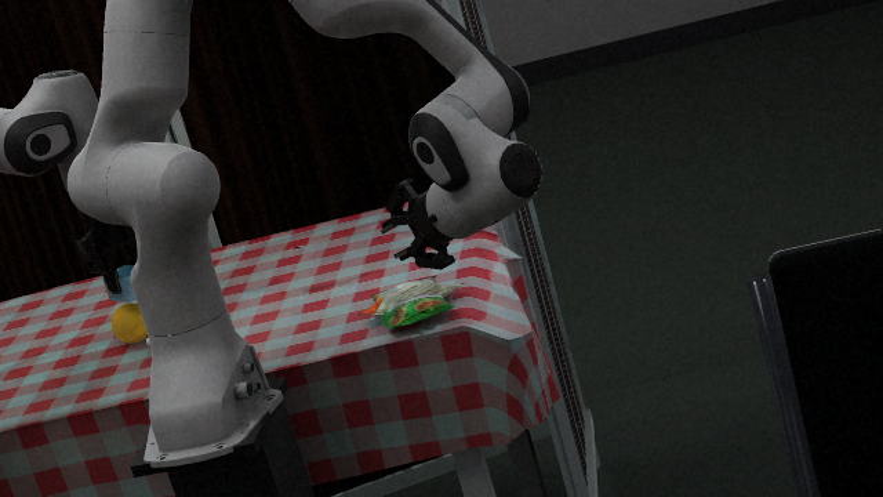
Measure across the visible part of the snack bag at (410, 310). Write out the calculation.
Actual size ~ 9.5 cm
Opposite edges: (382, 320), (445, 299)
Size in the image = sqrt((445 - 382)**2 + (320 - 299)**2) = 66 px
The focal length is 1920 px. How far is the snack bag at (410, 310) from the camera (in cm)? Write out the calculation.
Depth = focal length * actual size / size in the image = 1920 * 9.5 / 66 = 276.4 cm
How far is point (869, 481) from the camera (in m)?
2.181
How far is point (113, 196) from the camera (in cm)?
245.2
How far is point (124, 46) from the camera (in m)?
2.438
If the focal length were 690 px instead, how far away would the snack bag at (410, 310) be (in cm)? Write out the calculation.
Depth = focal length * actual size / size in the image = 690 * 9.5 / 66 = 99.3 cm
